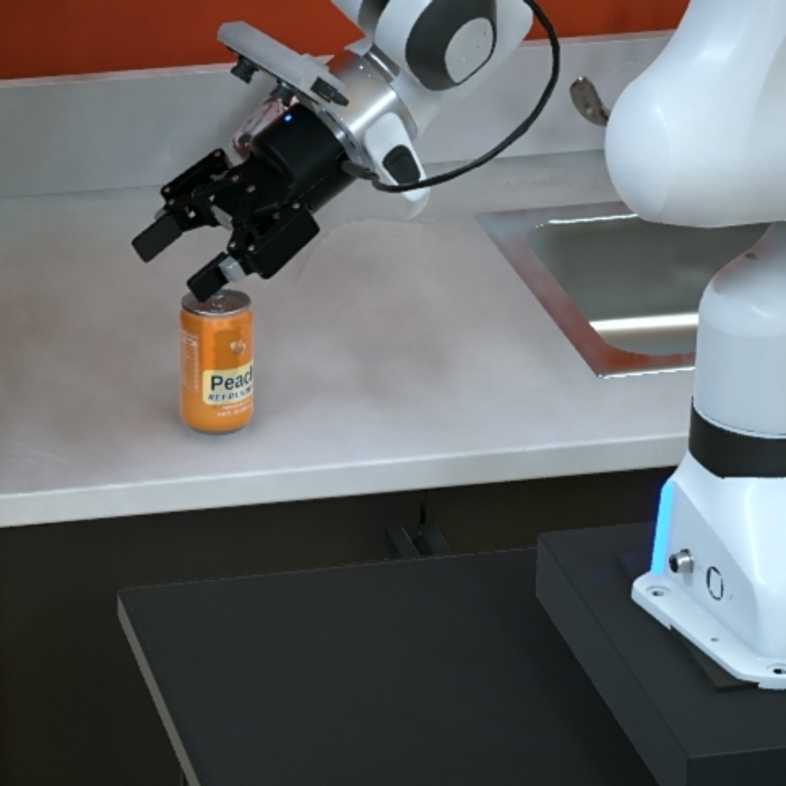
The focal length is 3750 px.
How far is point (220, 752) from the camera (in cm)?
251.8
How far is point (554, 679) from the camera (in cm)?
260.8
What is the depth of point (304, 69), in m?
2.730
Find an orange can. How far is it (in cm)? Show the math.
Pixel: (228, 395)
Edge pixels: (180, 361), (252, 361)
Size in the image = 252 - 180 = 72 px
Actual size ≈ 5.5 cm
Depth = focal length × actual size / size in the image = 3750 × 5.5 / 72 = 286.5 cm
